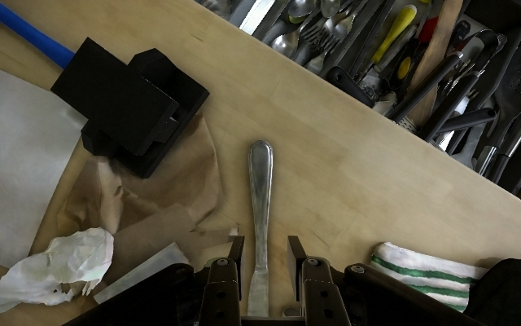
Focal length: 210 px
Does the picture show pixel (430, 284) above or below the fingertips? below
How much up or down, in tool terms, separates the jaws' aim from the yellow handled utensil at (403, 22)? up: 294 mm
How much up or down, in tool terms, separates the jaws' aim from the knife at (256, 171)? up: 49 mm
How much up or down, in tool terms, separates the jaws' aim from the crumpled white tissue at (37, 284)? down: 56 mm
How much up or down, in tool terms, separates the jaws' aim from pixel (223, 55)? up: 160 mm
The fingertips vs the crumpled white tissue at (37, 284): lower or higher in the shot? higher
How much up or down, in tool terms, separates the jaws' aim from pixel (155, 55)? up: 142 mm
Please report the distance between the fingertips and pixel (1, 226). approx. 262 mm
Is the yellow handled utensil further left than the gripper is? no
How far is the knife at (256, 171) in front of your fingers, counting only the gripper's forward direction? approx. 55 mm
